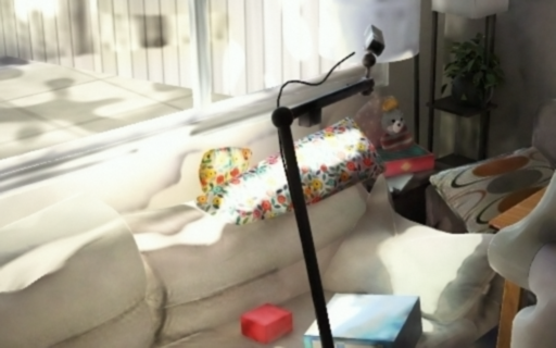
> From this vantage point, how far off is the red box located at x=268, y=328? (in m) Roughly is fine.
3.2 metres
> the depth at the spot at x=338, y=5? (in m) Roughly is fine.
3.6 metres
> Please tell me the depth of the shelf lamp located at x=484, y=7 as seen from the camera. (in m) Roughly is fine.
4.1 metres
> Am I right that the spot at x=384, y=4 is closer to the camera than the spot at x=293, y=170, or not? Return a boolean.
false
> Distance of the stuffed toy located at x=392, y=127 from the lens? (in m) Roughly is fine.
3.9 metres
